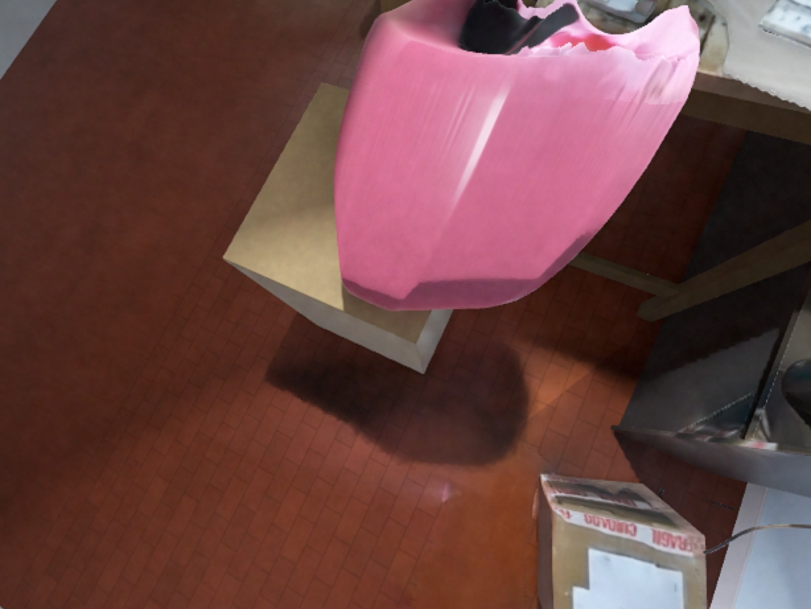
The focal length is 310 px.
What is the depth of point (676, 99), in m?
0.306
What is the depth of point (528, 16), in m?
0.446
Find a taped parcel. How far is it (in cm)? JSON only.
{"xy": [609, 605], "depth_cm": 80.5}
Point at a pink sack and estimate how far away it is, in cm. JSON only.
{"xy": [457, 93], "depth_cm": 33.4}
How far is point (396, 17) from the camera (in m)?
0.444
